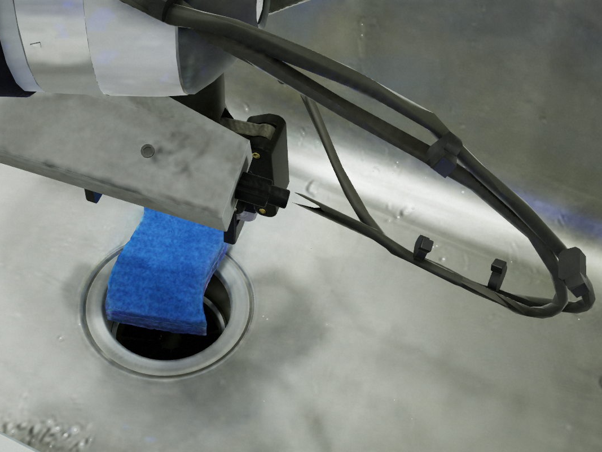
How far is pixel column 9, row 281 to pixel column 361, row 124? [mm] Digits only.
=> 415
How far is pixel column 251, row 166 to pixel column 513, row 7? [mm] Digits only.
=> 213
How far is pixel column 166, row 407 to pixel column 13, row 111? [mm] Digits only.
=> 244
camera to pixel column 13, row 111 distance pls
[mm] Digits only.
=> 346
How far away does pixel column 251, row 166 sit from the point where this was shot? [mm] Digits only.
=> 444
